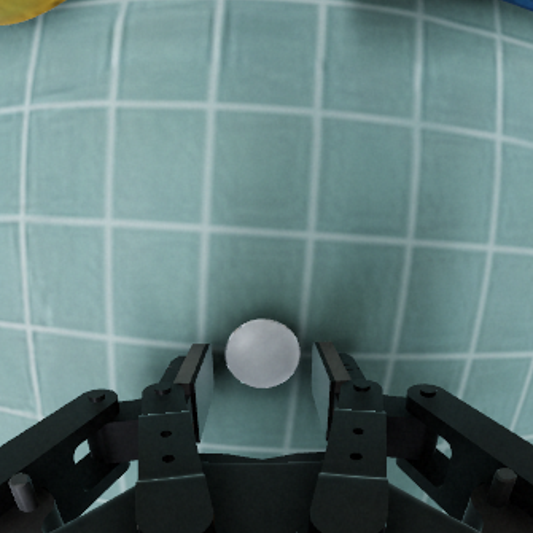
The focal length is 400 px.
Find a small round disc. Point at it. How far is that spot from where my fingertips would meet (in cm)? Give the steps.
Where the fingertips would meet: pixel (262, 371), depth: about 14.8 cm
Small round disc: pixel (271, 352), depth: about 14.7 cm
Forward = object depth - fingertip depth = 14.7 - 14.8 = -0.1 cm
Right of the fingertips: about 0.3 cm
Down from the fingertips: about -0.8 cm
Distance = sqrt(forward^2 + right^2 + down^2) = sqrt((-0.1)^2 + 0.3^2 + (-0.8)^2) = 0.9 cm
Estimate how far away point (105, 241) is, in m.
0.147
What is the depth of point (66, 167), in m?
0.141
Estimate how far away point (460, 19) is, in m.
0.121
